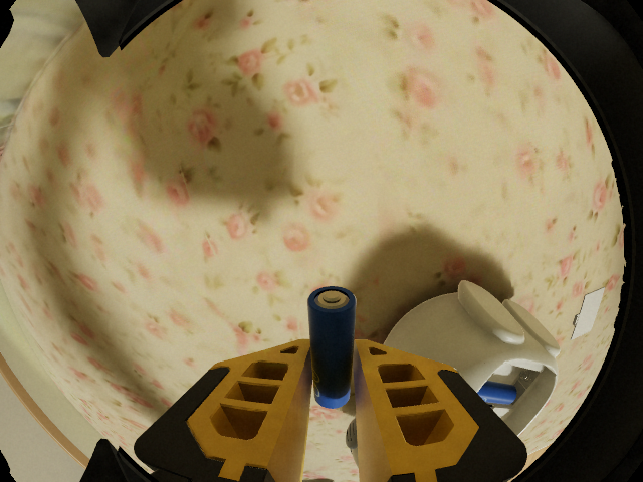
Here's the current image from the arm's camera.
Of the white battery cover located at <595, 299> and the blue battery located at <337, 321>, which has the smaller depth?
Answer:
the blue battery
Camera distance of the surface at <467, 71> (inches)?
Answer:
4.9 inches
distance from camera to the surface at <231, 192> (inches)?
Answer:
6.2 inches
How far into the scene is the surface at <249, 183>, counting from the camera (inches)?
Answer:
6.1 inches
depth of the surface at <396, 98>
Measure in inches.
Answer:
5.3 inches
Okay, how far behind the surface at <500, 49> does the surface at <209, 354> sit (inches)?
Answer:
3.5 inches
depth from camera for the surface at <288, 161>
Measure in inches.
Answer:
5.9 inches
